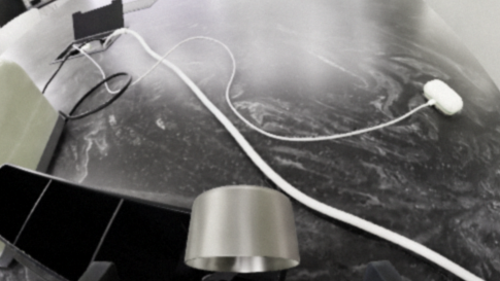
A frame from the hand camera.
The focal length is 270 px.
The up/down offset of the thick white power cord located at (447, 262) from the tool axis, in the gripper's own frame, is 0.067m down.
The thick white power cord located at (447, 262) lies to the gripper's right.
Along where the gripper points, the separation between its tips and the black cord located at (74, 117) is 0.300m.
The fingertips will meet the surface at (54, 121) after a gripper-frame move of 0.283m left, 0.032m up and 0.277m forward.
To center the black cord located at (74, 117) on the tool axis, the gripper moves 0.257m left and 0.034m up.
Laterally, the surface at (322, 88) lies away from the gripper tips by 0.110m right.
